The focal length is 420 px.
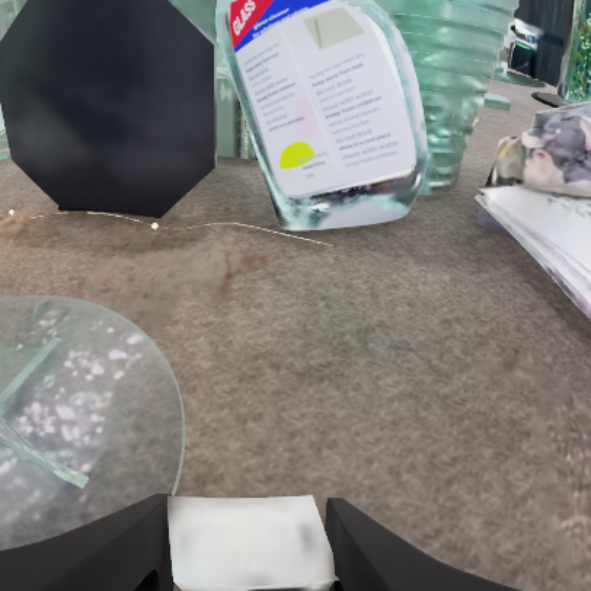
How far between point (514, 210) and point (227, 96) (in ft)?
0.725

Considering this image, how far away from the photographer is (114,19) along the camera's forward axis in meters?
0.169

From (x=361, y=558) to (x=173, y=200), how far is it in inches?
8.96

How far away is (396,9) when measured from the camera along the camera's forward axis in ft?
0.617

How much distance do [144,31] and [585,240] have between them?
24.7 cm

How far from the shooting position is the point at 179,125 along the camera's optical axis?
210mm

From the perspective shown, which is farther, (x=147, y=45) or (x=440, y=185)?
(x=440, y=185)

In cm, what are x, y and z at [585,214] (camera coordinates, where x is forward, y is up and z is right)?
(17.8, 3.5, 15.0)

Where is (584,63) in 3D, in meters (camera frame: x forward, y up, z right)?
(0.570, 0.406, 0.554)

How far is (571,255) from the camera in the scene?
0.171 meters

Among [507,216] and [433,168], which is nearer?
[507,216]

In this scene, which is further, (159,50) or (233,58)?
(233,58)

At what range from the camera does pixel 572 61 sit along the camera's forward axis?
0.573m

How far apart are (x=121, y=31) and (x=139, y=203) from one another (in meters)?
0.102

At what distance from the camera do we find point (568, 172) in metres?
0.200

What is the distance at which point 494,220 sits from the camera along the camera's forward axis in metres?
0.241

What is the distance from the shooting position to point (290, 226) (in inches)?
9.04

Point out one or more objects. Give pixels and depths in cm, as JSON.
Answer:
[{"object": "black octagonal slab", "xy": [114, 95], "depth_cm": 19.7}, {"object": "dark based glass ornament", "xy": [580, 15], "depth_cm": 51.5}, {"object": "small white box", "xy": [291, 555], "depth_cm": 5.6}, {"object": "clear spray bottle", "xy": [294, 88], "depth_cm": 20.3}]
